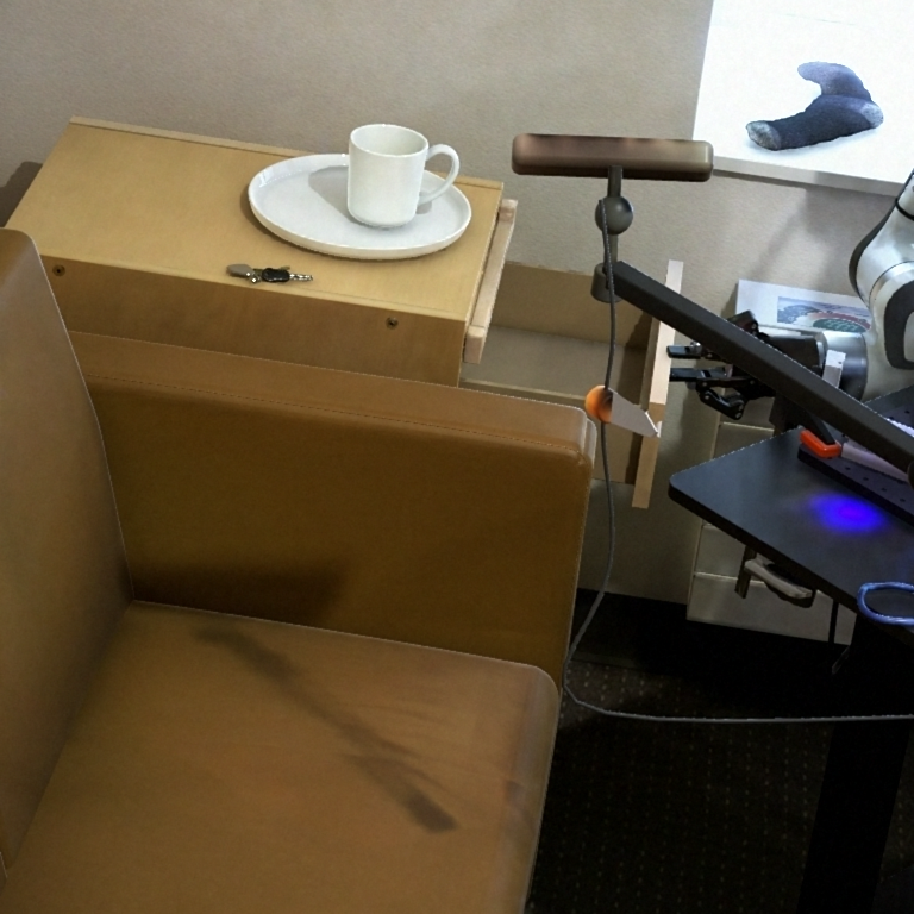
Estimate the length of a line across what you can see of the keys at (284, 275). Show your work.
Real size ≈ 8.3 cm
Opposite edges: (239, 274), (311, 276)
Size in the image = √((311 − 239)² + (276 − 274)²) = 72 px
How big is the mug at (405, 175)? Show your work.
Real size ≈ 12.7 cm
Opposite edges: (348, 174), (455, 177)
Size in the image = √((455 − 348)² + (177 − 174)²) = 107 px
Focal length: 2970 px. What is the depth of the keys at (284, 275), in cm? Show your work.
Distance = focal length × real size ÷ size in the image = 2970 × 8.3 ÷ 72 = 342.4 cm
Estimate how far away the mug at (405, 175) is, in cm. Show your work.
Distance = focal length × real size ÷ size in the image = 2970 × 12.7 ÷ 107 = 352.5 cm
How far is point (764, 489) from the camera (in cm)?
304.8
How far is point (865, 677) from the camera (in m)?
3.287
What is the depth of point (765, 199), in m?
3.736
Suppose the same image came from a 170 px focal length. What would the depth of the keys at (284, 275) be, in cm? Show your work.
Distance = focal length × real size ÷ size in the image = 170 × 8.3 ÷ 72 = 19.6 cm
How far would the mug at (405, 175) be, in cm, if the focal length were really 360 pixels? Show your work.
Distance = focal length × real size ÷ size in the image = 360 × 12.7 ÷ 107 = 42.7 cm
